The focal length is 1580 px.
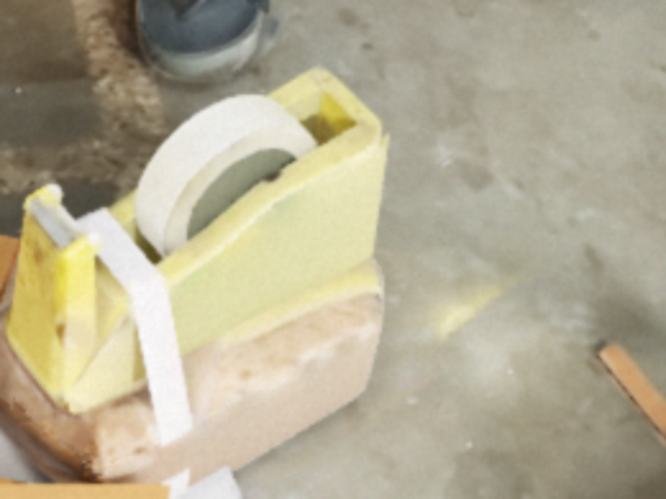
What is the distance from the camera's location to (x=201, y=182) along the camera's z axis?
91.2 centimetres

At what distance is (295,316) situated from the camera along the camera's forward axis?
39.77 inches

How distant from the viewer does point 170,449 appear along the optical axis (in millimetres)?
962

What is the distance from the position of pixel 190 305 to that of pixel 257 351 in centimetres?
6.7

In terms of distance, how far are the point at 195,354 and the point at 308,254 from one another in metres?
0.094

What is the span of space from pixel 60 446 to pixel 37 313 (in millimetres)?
86

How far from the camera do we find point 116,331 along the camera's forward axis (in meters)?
0.917

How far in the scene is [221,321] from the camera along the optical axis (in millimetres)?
980

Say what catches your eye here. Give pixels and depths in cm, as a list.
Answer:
- yellow tape dispenser [224,275]: 94.8 cm

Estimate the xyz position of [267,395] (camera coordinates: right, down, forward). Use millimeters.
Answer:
(-41, 92, 996)

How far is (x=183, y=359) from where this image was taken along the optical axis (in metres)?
0.976

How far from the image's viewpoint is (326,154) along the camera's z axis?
0.952 m

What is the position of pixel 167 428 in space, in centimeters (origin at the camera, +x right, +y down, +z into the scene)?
(-9.9, 10.8, 95.2)

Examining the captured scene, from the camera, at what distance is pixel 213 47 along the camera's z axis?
1.269m
